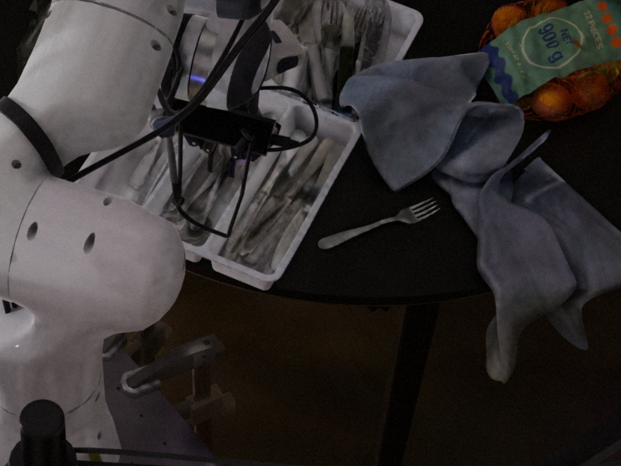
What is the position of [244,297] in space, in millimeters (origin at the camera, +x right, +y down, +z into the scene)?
(-112, 109, 3169)

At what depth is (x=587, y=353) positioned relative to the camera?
10.348ft

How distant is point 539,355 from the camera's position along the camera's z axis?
123.79 inches

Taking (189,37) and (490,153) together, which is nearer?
(189,37)

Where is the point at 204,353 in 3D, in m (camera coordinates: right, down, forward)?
(-0.110, 0.124, 1.929)

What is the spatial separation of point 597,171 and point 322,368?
2.633 feet

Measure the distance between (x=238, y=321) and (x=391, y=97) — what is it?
828 mm

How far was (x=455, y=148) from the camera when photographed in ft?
7.879

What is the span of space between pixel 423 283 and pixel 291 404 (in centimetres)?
78.8

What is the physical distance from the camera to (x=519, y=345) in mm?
3154

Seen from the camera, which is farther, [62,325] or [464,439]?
[464,439]

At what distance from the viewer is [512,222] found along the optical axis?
91.53 inches

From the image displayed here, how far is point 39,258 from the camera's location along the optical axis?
4.920 ft

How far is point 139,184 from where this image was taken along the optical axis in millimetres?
2358

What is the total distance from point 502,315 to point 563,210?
17.0cm

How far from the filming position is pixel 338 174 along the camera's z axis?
2.405m

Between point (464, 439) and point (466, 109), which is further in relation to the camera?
point (464, 439)

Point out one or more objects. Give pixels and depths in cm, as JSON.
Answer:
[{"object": "cloth towel", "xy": [422, 120], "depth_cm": 237.8}, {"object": "knife", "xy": [249, 246], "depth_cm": 230.1}, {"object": "cutlery tray", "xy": [342, 134], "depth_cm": 241.6}, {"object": "spoon", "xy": [209, 200], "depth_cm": 234.3}]
